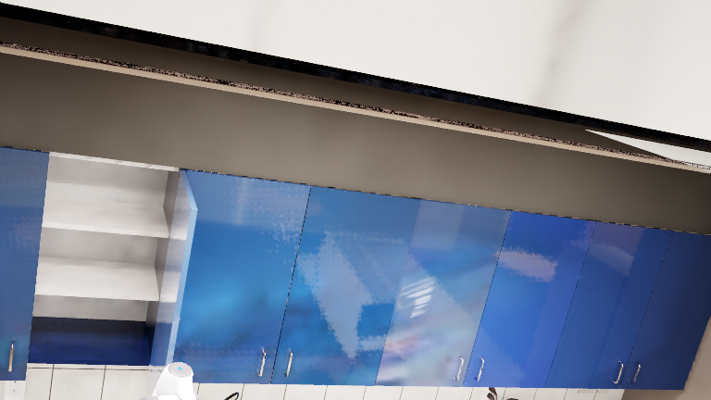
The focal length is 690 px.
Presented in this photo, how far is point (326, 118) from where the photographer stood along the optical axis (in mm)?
2521

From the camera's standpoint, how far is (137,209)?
266.8 cm

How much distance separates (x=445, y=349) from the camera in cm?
299.4

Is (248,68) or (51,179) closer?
(248,68)

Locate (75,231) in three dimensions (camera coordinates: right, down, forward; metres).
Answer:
(-1.086, 0.124, 2.682)

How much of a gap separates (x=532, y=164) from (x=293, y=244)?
105.5cm

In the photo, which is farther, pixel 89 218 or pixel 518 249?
pixel 518 249

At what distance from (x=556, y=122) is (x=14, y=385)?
245.7 cm

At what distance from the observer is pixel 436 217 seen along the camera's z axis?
2.776 m

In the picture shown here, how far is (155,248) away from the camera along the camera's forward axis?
9.202 feet

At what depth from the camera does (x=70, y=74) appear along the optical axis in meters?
2.200

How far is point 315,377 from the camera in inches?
111.06

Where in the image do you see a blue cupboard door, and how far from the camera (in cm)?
(189, 215), 202.2 cm

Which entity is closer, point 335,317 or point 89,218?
point 89,218

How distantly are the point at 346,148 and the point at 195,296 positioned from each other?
2.561ft

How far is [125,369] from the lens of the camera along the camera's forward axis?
294.1 cm

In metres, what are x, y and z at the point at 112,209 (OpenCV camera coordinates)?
(-0.916, 0.037, 2.606)

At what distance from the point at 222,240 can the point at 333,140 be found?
1.792 ft
